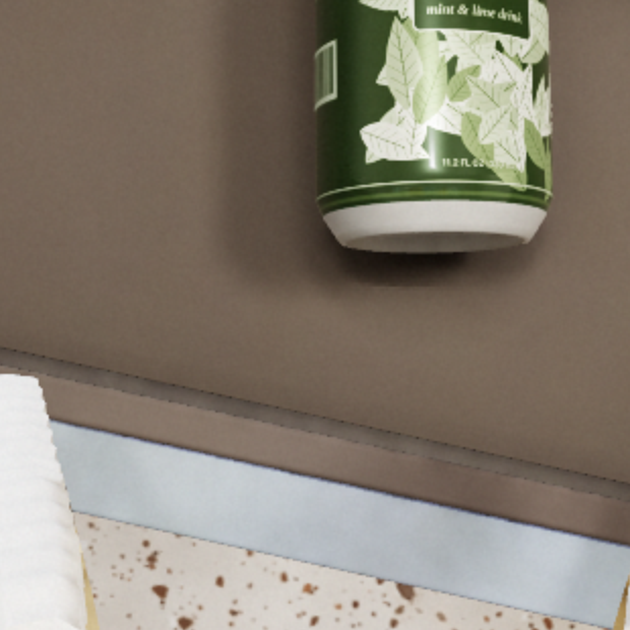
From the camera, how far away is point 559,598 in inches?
10.37

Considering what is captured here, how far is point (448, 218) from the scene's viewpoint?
0.307m

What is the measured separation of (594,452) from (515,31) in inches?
5.09

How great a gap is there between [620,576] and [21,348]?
195 mm

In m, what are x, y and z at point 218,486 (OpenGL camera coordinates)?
(-0.021, -0.037, -0.269)

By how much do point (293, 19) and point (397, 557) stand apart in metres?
0.183

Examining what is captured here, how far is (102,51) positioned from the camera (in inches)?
14.87

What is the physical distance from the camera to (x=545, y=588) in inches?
10.38

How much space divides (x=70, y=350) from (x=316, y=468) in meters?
0.130

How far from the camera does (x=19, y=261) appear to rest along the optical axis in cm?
37.5

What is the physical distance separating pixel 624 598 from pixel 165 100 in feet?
0.864

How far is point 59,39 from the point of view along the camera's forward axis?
1.242 ft

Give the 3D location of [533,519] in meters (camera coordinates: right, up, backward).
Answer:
(0.047, -0.044, -0.265)

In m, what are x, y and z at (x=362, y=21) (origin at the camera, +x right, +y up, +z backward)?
(0.012, 0.077, -0.312)

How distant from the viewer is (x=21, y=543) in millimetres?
145

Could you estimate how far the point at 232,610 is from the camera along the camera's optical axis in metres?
1.009

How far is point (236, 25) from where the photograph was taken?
376 millimetres
